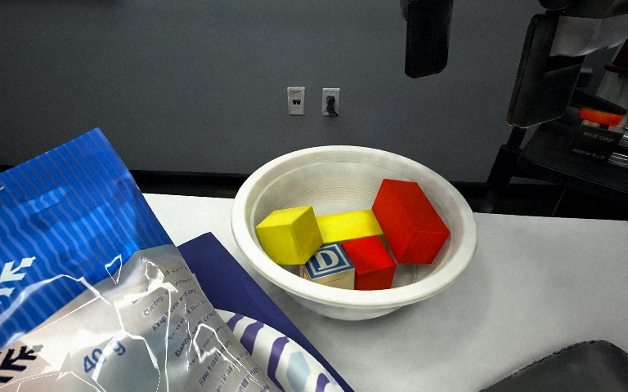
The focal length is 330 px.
> What distance separates the long red block at (410, 244) from the camera? (Unit: cm)
20.6
> Can you tell how far the small red block at (374, 267) is from the camera? (Unit: cm)
21.4
> Taking 48 centimetres as the threshold, is the yellow cube at (280, 233) beyond it from the camera?
no
> Please report the distance between the lens and the point at (527, 248). (Unit: cm)
27.5
